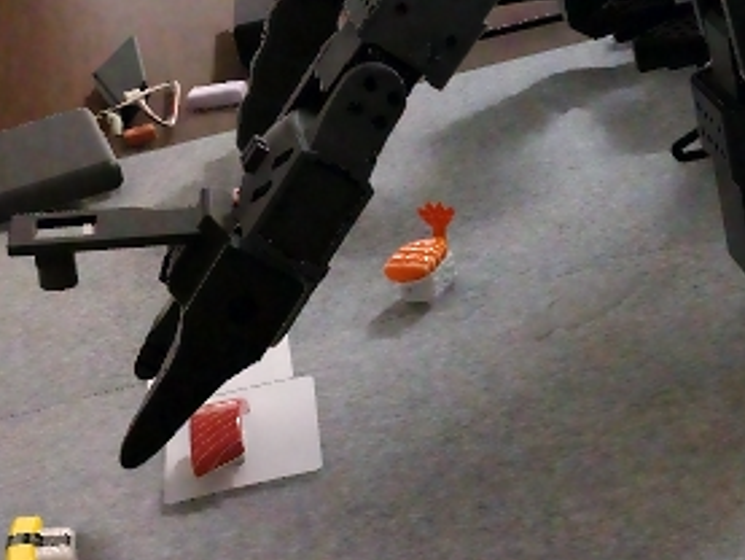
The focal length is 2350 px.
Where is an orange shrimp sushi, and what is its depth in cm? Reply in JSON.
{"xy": [423, 284], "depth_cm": 102.2}
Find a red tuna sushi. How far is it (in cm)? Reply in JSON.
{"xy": [221, 418], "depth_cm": 91.5}
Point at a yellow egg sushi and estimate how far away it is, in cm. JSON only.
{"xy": [49, 550], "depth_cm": 85.4}
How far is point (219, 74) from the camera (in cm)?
140.0
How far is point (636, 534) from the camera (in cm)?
81.7
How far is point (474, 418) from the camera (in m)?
0.921
